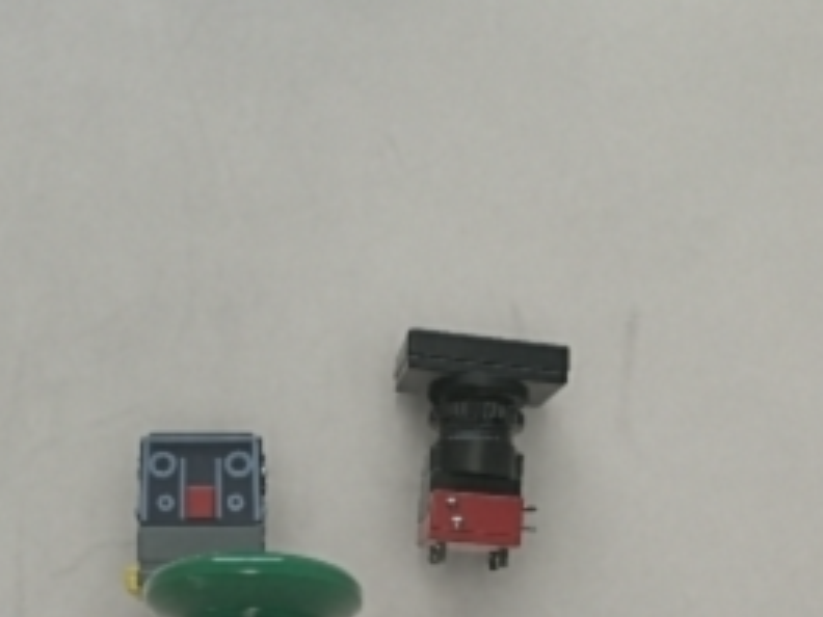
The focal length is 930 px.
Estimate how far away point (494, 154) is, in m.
0.32
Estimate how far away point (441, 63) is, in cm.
33.3
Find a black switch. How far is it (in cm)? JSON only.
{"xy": [481, 428], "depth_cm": 24.4}
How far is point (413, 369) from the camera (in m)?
0.25
